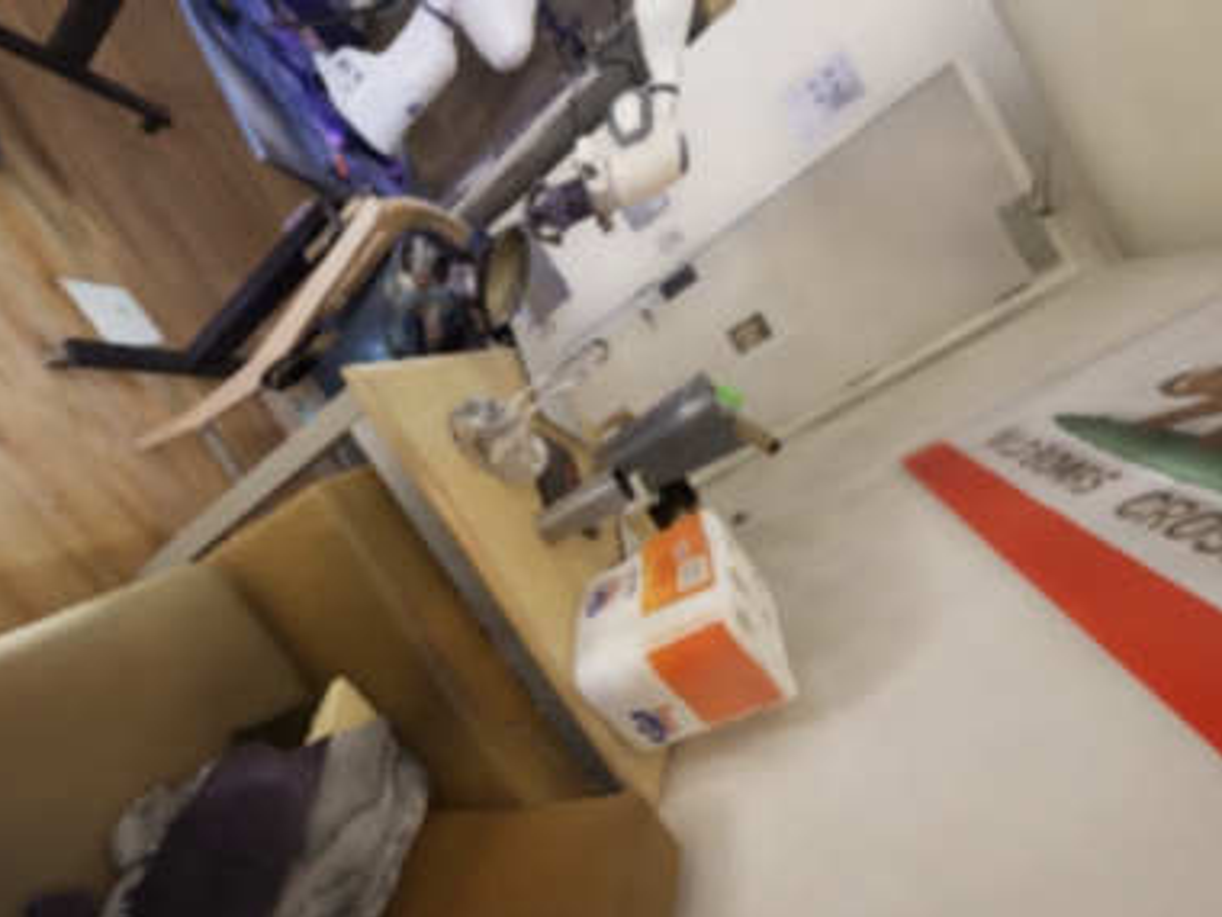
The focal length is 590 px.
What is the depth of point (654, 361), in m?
2.957
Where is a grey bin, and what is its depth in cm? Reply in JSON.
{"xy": [686, 435], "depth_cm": 142.0}
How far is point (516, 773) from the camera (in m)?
0.894
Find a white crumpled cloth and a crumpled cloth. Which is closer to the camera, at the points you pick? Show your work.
White crumpled cloth: pixel (525, 448), depth: about 112.3 cm
Crumpled cloth: pixel (377, 815), depth: about 80.7 cm
Depths: 80.7 < 112.3
Closer to the camera: crumpled cloth
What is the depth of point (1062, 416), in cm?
141.5
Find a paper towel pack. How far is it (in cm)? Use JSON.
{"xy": [696, 635], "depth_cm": 88.4}
